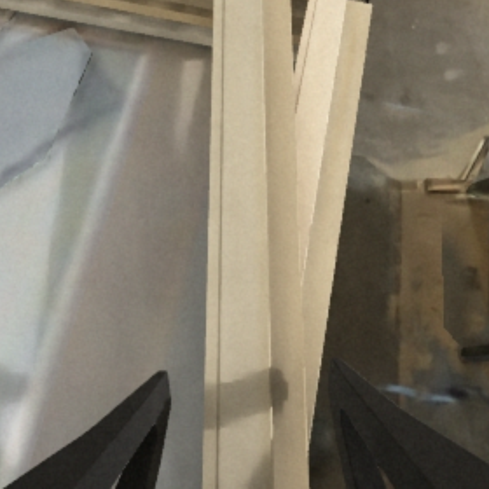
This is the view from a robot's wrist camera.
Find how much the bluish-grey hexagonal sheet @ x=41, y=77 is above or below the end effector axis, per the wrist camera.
10.8cm up.
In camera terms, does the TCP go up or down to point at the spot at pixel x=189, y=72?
Up.
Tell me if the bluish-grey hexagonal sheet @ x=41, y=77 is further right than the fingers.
No.
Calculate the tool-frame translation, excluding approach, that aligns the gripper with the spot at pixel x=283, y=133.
1.6cm right, then 7.4cm up.
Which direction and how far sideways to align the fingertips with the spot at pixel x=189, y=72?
4.4cm left.
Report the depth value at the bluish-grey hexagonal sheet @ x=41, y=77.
Roughly 22.7cm.
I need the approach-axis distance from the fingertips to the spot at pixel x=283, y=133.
Roughly 6.9cm.
